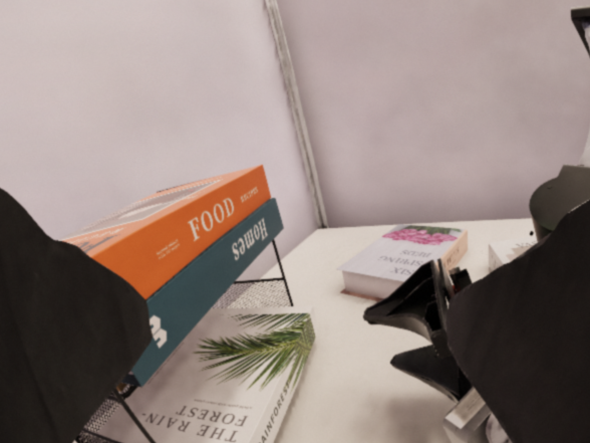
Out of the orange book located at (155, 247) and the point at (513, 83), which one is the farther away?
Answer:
the point at (513, 83)
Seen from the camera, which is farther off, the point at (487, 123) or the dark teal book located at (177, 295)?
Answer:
the point at (487, 123)
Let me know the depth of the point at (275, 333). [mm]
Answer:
approximately 398 mm
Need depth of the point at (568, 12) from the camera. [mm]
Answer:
approximately 502 mm
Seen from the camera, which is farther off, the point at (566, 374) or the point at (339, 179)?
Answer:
the point at (339, 179)
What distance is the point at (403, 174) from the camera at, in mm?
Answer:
approximately 866 mm
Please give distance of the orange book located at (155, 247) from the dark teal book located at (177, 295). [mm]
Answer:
approximately 37 mm
